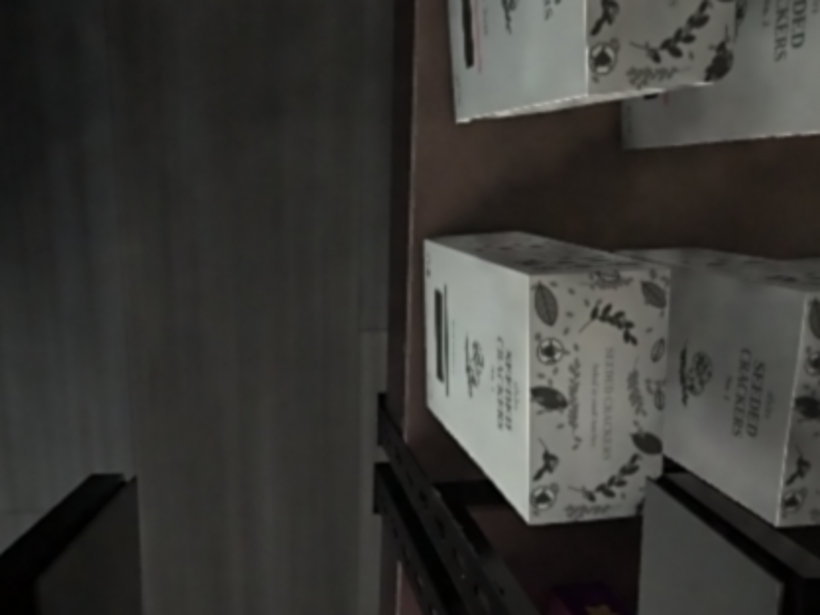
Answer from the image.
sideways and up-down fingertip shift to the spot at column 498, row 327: 6.4cm right, then 1.4cm up
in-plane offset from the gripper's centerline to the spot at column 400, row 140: 2.7cm right, then 12.7cm up
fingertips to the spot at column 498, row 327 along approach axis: 20.3cm
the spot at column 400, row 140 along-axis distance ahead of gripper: 36.7cm
